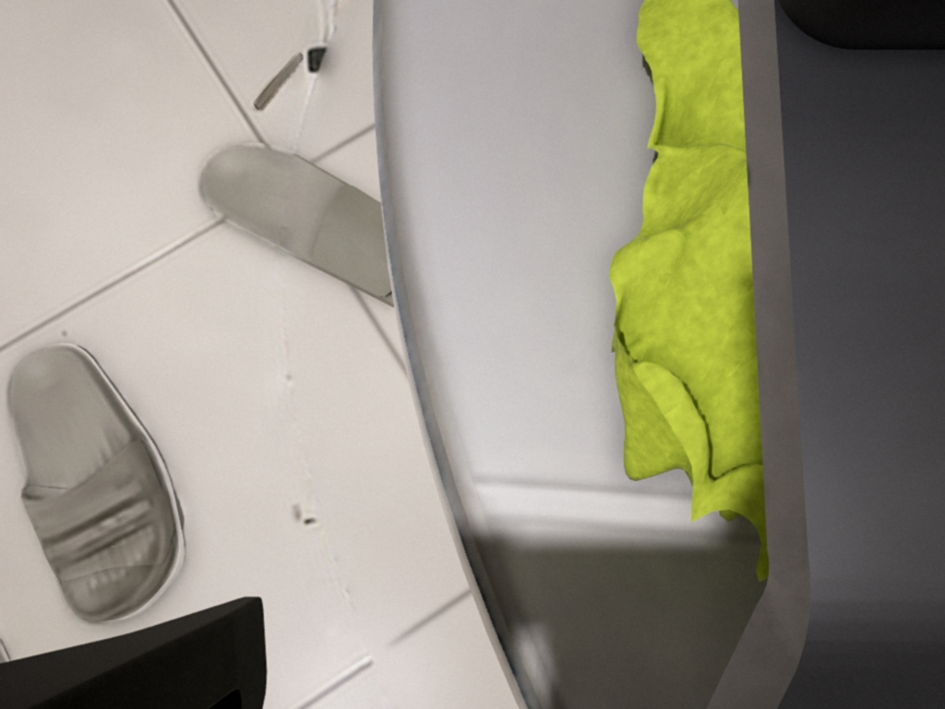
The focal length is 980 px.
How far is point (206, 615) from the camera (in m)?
0.12
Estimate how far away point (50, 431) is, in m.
0.95
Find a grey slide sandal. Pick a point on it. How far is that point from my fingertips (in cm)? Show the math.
Where the fingertips would meet: pixel (615, 639), depth ≈ 13.9 cm
Grey slide sandal: pixel (91, 438), depth ≈ 94.3 cm
Ahead = object depth − fingertip depth = 94.3 − 13.9 = 80.4 cm
Right of the fingertips ≈ -38.7 cm
Down from the fingertips ≈ 4.1 cm
Straight-line distance = √(ahead² + right² + down²) = √(80.4² + (-38.7)² + 4.1²) = 89.3 cm
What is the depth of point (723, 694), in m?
0.03
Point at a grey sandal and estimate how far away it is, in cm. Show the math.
Location: (238, 191)
Edge pixels: (289, 254), (329, 173)
Span in the image = √((329 − 289)² + (254 − 173)²) = 90 px
Physical span ≈ 9.6 cm
Distance from the camera = focal length × physical span / span in the image = 980 × 9.6 / 90 = 104.5 cm
